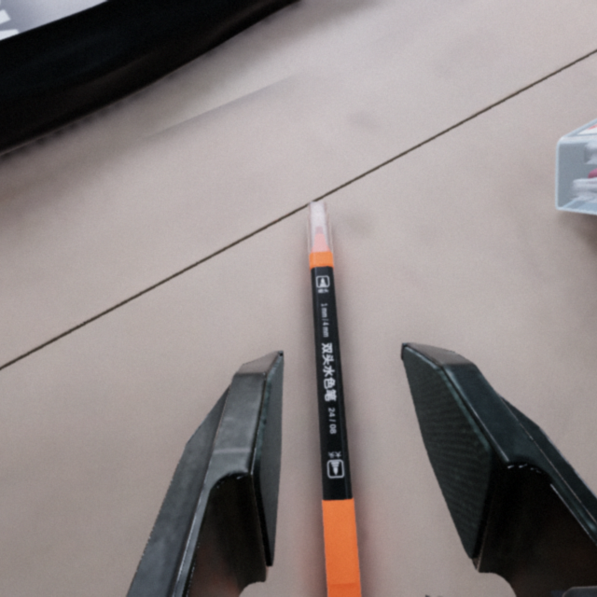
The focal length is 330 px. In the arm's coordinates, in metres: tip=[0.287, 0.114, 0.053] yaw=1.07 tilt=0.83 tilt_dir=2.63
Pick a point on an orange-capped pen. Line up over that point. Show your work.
Orange-capped pen: at (328, 384)
Where the gripper would land: (338, 369)
Gap right in the image ≈ -0.004 m
Gap up in the image ≈ -0.006 m
Image right, in the arm's axes = (cos(yaw), sin(yaw)) = (cos(1.07), sin(1.07)) = (0.480, 0.877)
Image up, in the arm's axes = (-sin(yaw), cos(yaw)) = (-0.877, 0.480)
Move = gap right · image right + gap up · image up = -0.004 · (0.480, 0.877) + (-0.006) · (-0.877, 0.480) = (0.003, -0.006) m
Goal = tip + move = (0.287, 0.114) + (0.003, -0.006) = (0.290, 0.108) m
Distance to move = √(0.003² + (-0.006)²) = 0.007 m
Lined up before the move (within 0.02 m)? 0.007 < 0.02, so yes
